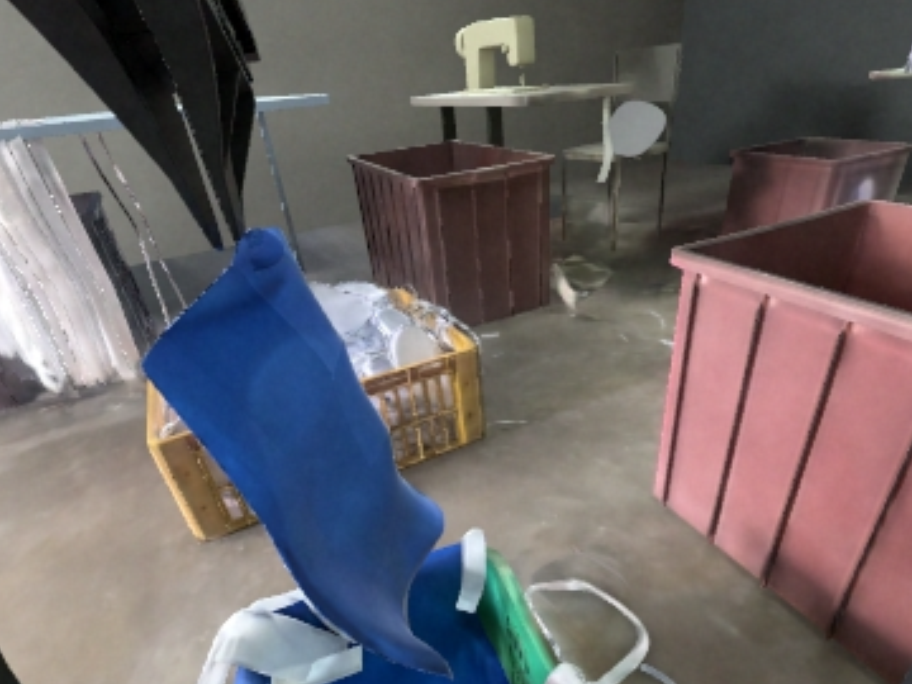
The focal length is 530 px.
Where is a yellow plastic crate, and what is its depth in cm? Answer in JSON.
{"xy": [467, 406], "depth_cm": 133.1}
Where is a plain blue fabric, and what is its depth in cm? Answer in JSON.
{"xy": [353, 495], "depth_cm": 36.6}
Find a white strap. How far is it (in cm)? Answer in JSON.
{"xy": [609, 682], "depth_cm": 73.9}
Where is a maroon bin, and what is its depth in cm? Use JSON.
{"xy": [467, 262], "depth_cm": 188.2}
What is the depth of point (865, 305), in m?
0.64
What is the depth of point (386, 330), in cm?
131.3
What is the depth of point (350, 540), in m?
0.36
